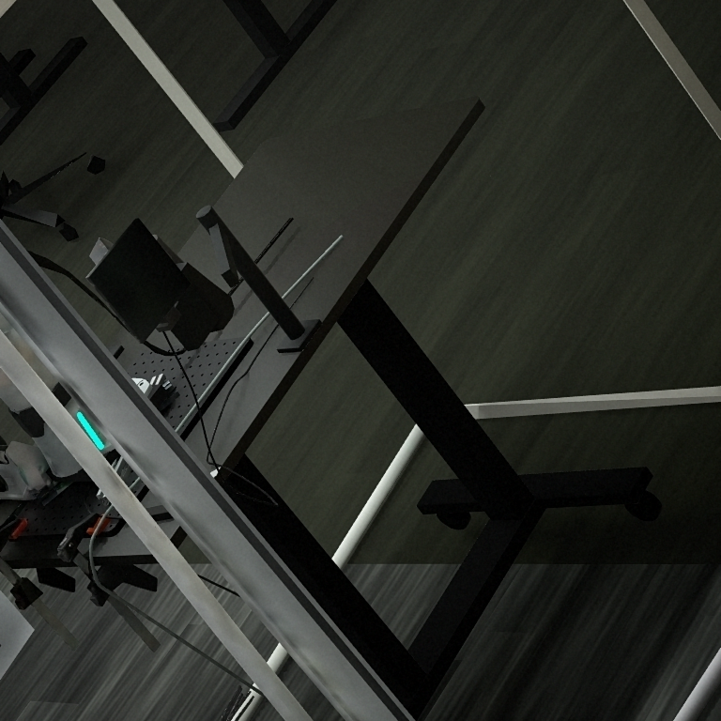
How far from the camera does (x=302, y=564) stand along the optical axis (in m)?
4.951

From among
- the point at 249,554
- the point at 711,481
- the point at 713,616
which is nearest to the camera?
the point at 249,554

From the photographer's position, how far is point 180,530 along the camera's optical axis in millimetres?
4416

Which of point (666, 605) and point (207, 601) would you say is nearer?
point (207, 601)

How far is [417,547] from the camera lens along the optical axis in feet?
18.783

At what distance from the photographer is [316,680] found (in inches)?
149.43

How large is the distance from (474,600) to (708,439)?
58.1 centimetres

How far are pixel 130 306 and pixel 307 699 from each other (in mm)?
2073

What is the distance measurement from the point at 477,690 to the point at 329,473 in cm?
105.3

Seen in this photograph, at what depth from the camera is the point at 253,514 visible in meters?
4.902

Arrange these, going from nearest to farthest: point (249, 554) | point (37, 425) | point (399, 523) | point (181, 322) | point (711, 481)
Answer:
1. point (249, 554)
2. point (181, 322)
3. point (37, 425)
4. point (711, 481)
5. point (399, 523)

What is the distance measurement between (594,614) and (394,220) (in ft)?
2.977

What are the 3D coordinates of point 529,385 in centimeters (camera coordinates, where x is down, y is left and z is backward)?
(5.4, -36.5, -595.5)

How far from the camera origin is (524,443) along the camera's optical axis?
18.998ft

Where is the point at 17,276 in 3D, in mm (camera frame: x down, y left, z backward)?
(-102, 418, -3365)

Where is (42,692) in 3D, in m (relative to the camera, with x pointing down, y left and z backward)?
(0.741, 0.709, -6.168)

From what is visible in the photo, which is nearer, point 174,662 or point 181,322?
point 181,322

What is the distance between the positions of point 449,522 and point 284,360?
3.634ft

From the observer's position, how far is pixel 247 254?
4569mm

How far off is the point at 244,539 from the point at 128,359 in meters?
1.486

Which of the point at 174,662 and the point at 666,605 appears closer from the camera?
the point at 666,605

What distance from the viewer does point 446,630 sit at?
5.210 m

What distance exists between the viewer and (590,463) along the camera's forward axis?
18.341 ft
